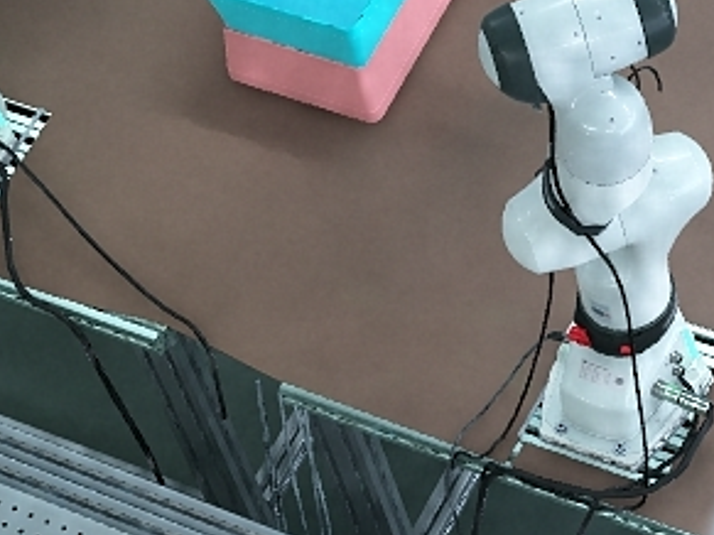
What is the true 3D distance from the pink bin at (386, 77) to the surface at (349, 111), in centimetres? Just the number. 7
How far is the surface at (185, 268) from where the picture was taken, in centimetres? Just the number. 439
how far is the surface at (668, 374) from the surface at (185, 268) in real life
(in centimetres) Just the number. 70
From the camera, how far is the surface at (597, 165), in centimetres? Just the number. 364
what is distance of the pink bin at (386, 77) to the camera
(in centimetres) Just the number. 445
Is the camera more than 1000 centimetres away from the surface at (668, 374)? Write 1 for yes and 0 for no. 0
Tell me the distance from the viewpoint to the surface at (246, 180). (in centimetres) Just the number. 445
